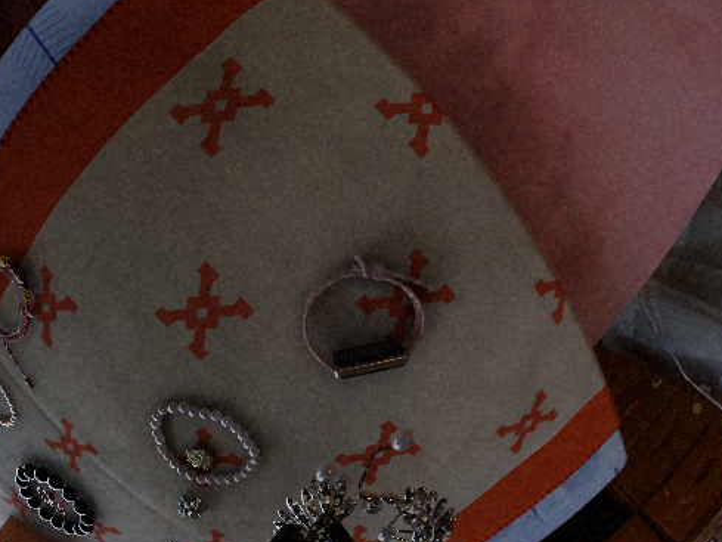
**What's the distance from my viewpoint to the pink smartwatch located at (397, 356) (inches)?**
It's about 7.3 in away.

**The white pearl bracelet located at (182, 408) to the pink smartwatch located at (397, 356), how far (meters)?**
Around 0.136 m, point to point.

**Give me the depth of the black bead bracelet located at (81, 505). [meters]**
0.183 m or so.

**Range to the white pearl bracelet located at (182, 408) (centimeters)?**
About 18.6 cm.

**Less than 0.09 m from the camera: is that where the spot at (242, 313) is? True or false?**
False

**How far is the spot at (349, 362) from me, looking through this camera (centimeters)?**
Roughly 18.1 cm.

